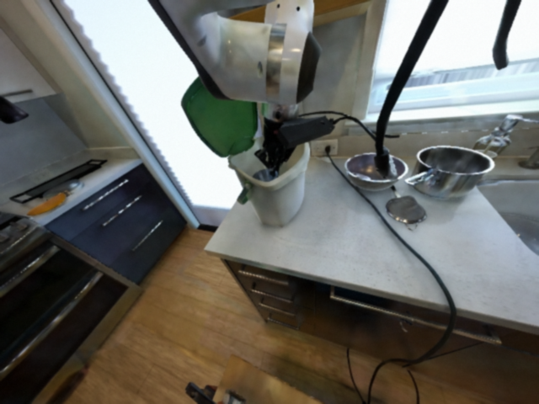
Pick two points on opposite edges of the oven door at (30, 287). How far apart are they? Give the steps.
True span ≈ 31.4 cm
Edges: (10, 265), (50, 308)
Apparent span = √((50 − 10)² + (308 − 265)²) = 59 px
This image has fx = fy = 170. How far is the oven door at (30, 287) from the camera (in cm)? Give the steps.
Distance = focal length × true span / apparent span = 170 × 31.4 / 59 = 90.5 cm
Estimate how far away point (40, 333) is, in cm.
89.0
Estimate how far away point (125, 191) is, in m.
1.309
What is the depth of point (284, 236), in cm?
54.7
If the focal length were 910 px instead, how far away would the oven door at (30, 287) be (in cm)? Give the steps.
Distance = focal length × true span / apparent span = 910 × 31.4 / 59 = 484.3 cm
